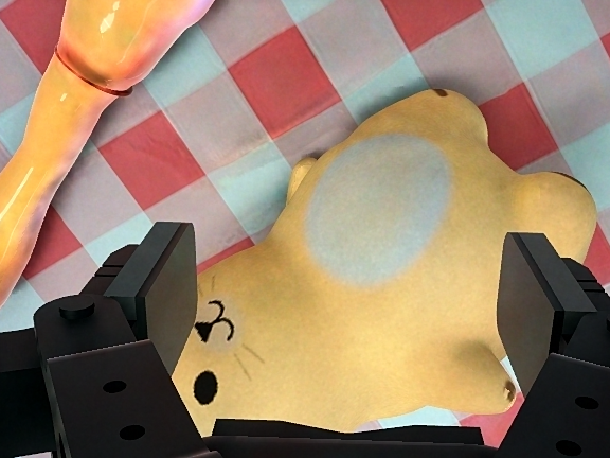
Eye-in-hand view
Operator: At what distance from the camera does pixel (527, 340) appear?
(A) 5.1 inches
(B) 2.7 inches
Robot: A
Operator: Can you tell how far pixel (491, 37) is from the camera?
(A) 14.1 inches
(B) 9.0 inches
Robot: A
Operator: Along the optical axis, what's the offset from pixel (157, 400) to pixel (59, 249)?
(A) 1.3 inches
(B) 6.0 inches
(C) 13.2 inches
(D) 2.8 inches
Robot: C
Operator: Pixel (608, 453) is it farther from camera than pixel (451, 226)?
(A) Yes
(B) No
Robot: B
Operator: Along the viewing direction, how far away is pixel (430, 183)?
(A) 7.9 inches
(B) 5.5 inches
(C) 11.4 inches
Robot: C
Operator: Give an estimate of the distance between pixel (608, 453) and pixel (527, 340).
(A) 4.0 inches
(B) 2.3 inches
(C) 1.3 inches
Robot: B
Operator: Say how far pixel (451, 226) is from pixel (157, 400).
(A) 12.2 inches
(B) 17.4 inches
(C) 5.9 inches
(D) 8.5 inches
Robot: D
